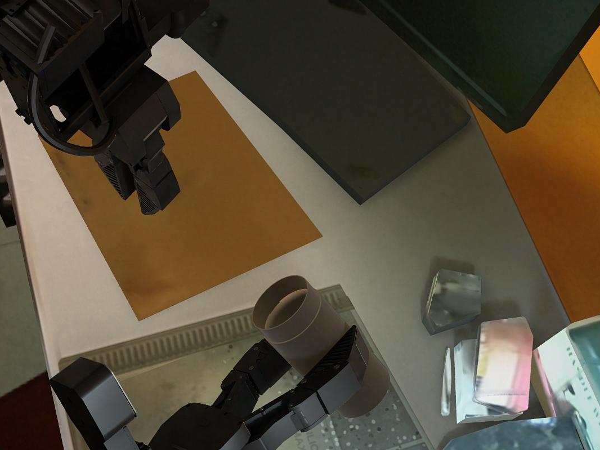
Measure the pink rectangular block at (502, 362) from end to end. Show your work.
Physical size ≈ 8.8 cm
Edge pixels: (499, 411), (506, 318)
Size in the image = √((506 − 499)² + (411 − 318)²) = 93 px
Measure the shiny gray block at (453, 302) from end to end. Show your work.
Physical size ≈ 5.7 cm
Edge pixels: (448, 329), (460, 272)
Size in the image = √((460 − 448)² + (329 − 272)²) = 58 px
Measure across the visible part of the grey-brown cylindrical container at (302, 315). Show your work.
Physical size ≈ 5.7 cm
Edge pixels: (272, 346), (322, 296)
Size in the image = √((322 − 272)² + (346 − 296)²) = 71 px
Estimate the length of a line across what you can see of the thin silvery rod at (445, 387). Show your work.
Physical size ≈ 6.4 cm
Edge pixels: (445, 416), (447, 349)
Size in the image = √((447 − 445)² + (416 − 349)²) = 67 px
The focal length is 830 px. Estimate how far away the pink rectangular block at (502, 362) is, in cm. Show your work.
Depth = focal length × physical size ÷ size in the image = 830 × 8.8 ÷ 93 = 78.5 cm
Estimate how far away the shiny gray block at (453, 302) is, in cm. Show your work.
Depth = focal length × physical size ÷ size in the image = 830 × 5.7 ÷ 58 = 81.6 cm
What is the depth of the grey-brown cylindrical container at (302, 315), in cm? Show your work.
Depth = focal length × physical size ÷ size in the image = 830 × 5.7 ÷ 71 = 66.6 cm
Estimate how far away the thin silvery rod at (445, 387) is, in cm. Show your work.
Depth = focal length × physical size ÷ size in the image = 830 × 6.4 ÷ 67 = 79.3 cm
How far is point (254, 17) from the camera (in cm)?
92.9
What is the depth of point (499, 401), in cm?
75.4
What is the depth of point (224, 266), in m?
0.820
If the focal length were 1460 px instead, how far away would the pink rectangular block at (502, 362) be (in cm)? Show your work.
Depth = focal length × physical size ÷ size in the image = 1460 × 8.8 ÷ 93 = 138.2 cm
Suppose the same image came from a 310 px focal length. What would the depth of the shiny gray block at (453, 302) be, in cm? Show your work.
Depth = focal length × physical size ÷ size in the image = 310 × 5.7 ÷ 58 = 30.5 cm
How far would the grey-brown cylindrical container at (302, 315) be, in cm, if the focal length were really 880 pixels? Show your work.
Depth = focal length × physical size ÷ size in the image = 880 × 5.7 ÷ 71 = 70.6 cm
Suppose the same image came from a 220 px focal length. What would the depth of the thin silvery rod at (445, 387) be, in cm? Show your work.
Depth = focal length × physical size ÷ size in the image = 220 × 6.4 ÷ 67 = 21.0 cm
